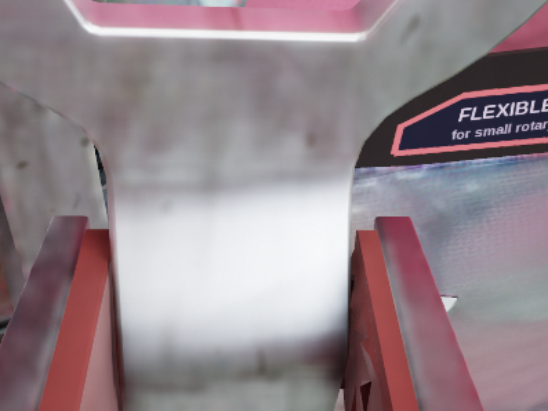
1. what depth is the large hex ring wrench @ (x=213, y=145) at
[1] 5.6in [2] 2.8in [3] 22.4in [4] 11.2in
[2]
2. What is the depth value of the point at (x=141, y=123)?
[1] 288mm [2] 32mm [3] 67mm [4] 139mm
[3]
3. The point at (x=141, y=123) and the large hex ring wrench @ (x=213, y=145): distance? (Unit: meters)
0.007m.
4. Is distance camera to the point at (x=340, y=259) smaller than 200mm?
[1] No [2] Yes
[2]
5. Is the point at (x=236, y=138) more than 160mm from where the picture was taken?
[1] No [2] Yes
[1]
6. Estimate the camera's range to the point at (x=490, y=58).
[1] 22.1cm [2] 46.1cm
[1]
